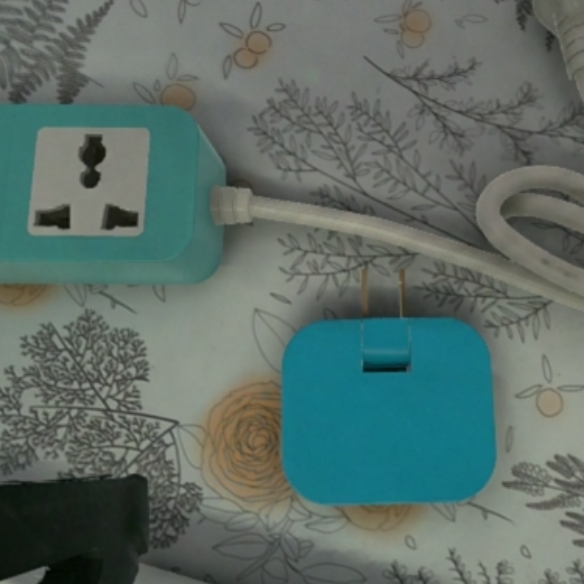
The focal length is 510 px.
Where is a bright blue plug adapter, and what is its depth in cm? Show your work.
Location: (324, 416)
Edge pixels: (281, 389), (492, 383)
Size in the image = √((492 - 281)² + (389 - 383)²) = 211 px
Actual size ≈ 6.5 cm
Depth = focal length · actual size / size in the image = 510 · 6.5 / 211 = 15.7 cm
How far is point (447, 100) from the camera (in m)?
0.190
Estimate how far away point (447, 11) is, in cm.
19.5
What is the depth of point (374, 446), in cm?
15.4
